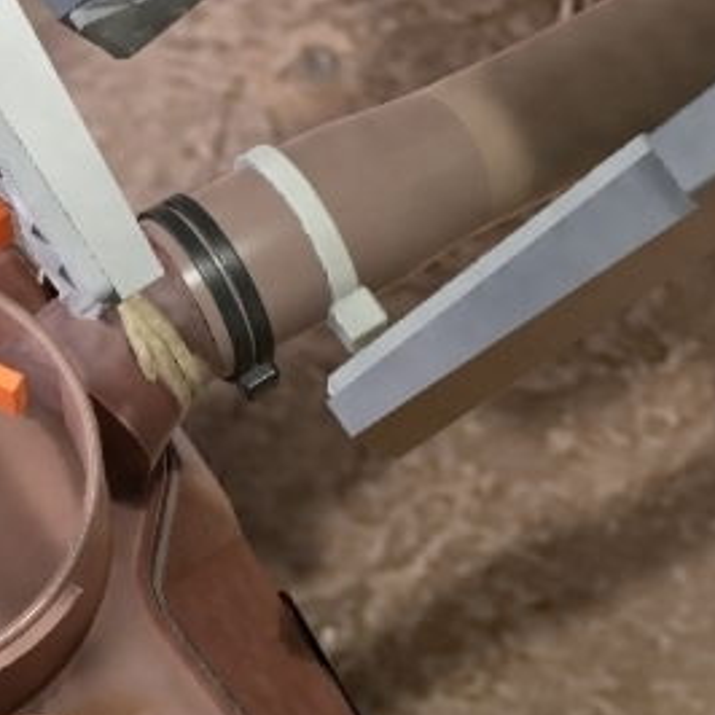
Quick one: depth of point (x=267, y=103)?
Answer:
Approximately 62.3 centimeters
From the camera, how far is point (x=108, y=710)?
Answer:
Approximately 54.4 centimeters
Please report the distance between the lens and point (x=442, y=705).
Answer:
Approximately 59.9 centimeters
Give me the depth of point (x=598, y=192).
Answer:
Approximately 51.3 centimeters
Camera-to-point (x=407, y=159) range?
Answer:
Approximately 55.0 centimeters
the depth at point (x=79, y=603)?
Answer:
Approximately 53.7 centimeters
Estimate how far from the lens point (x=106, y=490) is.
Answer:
Approximately 55.1 centimeters
